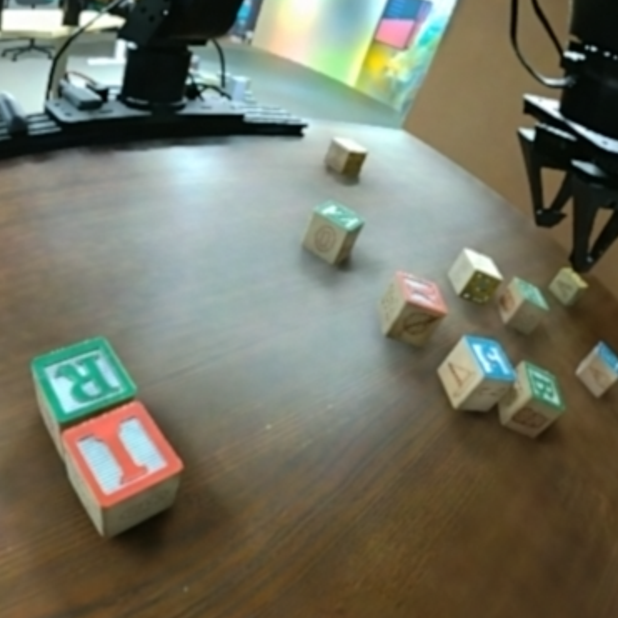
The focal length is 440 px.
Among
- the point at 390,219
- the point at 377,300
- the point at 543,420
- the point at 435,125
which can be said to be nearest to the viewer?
the point at 543,420

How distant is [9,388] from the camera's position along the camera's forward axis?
14.8 centimetres

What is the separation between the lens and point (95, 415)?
0.422 ft

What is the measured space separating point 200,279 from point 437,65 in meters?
0.723

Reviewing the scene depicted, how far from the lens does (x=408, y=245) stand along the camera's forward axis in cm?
38.1

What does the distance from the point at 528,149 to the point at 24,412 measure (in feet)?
1.146

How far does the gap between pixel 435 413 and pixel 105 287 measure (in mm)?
190

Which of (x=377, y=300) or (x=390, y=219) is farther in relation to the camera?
(x=390, y=219)

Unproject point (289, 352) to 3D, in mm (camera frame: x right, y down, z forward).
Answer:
(-10, 22, 224)

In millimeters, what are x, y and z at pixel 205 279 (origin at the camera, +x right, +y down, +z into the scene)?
(-59, -18, 246)

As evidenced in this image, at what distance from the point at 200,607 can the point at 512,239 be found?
0.554 m

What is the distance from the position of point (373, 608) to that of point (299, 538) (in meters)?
0.041

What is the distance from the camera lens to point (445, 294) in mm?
339

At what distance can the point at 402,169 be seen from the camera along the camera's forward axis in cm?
57.2

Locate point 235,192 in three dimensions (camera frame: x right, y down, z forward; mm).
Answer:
(-57, -95, 343)

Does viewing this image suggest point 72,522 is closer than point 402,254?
Yes

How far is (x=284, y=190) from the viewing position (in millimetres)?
376

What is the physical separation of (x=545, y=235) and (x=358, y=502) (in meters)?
0.633

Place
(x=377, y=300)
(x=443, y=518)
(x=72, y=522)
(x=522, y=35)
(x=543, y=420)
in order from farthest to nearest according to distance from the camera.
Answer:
1. (x=522, y=35)
2. (x=377, y=300)
3. (x=543, y=420)
4. (x=443, y=518)
5. (x=72, y=522)

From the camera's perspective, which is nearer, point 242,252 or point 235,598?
point 235,598

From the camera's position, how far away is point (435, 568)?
0.159 metres

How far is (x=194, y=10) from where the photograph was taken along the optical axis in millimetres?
291

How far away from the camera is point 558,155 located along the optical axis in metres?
0.246
